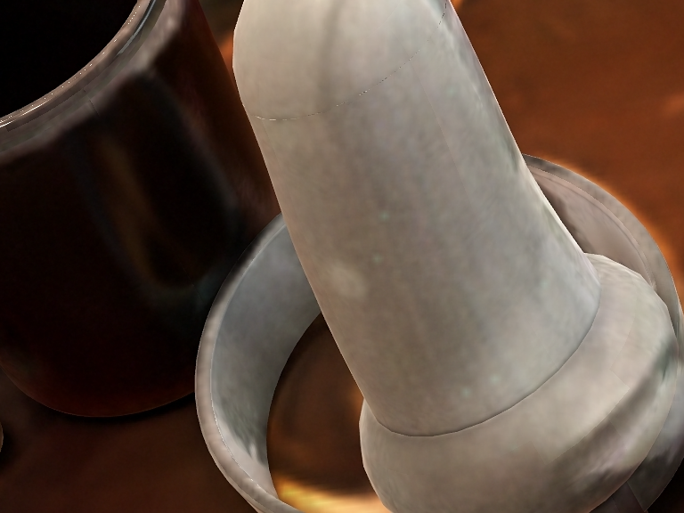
> Need depth of the whitish rounded cylinder located at (x=408, y=221) from the camera. Give it in inches. Just the number.
13.8
> Need depth of pixel (x=465, y=351) from the camera. Give it in inches. Just the number.
14.3
> Need depth of pixel (x=391, y=9) from the camera. Give it in inches. Just the number.
13.2
> Need depth of pixel (x=654, y=221) from the camera. Give it in inches. Just the number.
17.8
> Need depth of pixel (x=410, y=484) from the camera. Give it in inches. Just the number.
14.9
> Need depth of pixel (x=337, y=111) from the camera. Give it in inches. Just the number.
13.3
